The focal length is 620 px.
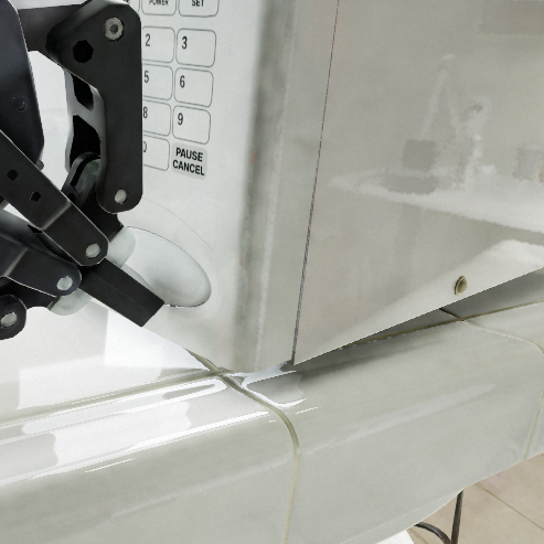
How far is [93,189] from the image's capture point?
182 mm

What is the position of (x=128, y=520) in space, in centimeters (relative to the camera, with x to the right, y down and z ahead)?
(-4.2, 7.3, 18.1)

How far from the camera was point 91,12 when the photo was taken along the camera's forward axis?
0.500ft

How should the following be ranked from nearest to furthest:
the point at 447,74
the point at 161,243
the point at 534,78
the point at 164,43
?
the point at 164,43 < the point at 161,243 < the point at 447,74 < the point at 534,78

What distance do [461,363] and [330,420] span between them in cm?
8.2

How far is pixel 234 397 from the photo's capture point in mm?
235

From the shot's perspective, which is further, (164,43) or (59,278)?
(164,43)

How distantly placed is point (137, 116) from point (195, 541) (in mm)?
135

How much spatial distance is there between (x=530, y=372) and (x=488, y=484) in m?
1.617

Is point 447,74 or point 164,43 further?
point 447,74

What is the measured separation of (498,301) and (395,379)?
0.148 m

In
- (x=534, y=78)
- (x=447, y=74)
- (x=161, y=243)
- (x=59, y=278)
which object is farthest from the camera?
(x=534, y=78)

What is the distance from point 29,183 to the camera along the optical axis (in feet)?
0.517

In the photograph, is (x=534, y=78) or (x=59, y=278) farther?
(x=534, y=78)

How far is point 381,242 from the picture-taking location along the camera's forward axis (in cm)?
25.0

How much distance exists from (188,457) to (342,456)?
0.065m

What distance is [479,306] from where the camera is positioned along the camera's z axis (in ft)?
1.204

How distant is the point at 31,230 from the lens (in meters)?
0.195

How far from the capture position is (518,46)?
0.923 ft

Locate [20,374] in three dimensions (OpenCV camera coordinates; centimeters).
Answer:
(-9.7, 4.0, 23.6)

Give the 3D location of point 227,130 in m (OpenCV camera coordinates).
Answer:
(-0.014, -0.044, 0.196)

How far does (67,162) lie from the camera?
0.193 meters

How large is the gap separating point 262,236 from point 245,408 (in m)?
0.066
